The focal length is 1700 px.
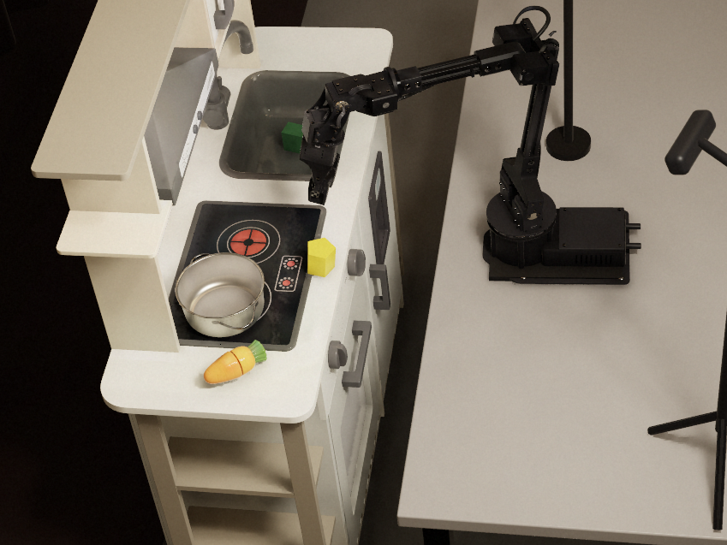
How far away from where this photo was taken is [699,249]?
2485 mm

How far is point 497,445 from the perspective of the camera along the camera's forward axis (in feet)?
7.45

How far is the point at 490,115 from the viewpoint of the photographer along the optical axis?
272.7 cm

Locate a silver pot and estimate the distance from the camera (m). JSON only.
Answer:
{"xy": [232, 288], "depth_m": 2.344}

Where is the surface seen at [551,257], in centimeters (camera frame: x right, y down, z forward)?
(27.3, -2.1, 246.2)

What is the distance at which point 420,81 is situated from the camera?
7.270ft

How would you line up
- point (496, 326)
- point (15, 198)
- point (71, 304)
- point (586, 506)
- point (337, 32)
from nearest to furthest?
1. point (586, 506)
2. point (496, 326)
3. point (337, 32)
4. point (71, 304)
5. point (15, 198)

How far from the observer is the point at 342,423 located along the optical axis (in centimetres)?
252.9

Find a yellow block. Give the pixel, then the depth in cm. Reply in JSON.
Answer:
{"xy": [318, 247], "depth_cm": 233.2}

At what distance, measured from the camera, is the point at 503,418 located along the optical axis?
90.58 inches

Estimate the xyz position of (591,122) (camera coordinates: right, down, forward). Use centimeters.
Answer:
(36.1, -23.7, 269.4)

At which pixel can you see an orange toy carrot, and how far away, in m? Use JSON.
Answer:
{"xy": [236, 363], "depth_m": 2.212}

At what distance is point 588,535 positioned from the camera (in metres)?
2.17

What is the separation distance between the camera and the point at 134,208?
208.2cm

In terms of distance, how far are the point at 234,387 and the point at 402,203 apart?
1.07 meters

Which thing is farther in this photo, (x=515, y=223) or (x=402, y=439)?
(x=402, y=439)

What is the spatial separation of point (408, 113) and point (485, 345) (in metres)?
1.10

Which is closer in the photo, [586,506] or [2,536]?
[586,506]

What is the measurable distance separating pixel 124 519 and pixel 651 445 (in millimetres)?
948

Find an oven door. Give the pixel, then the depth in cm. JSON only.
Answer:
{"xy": [347, 416], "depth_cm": 256.4}

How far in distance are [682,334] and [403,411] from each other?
0.65m
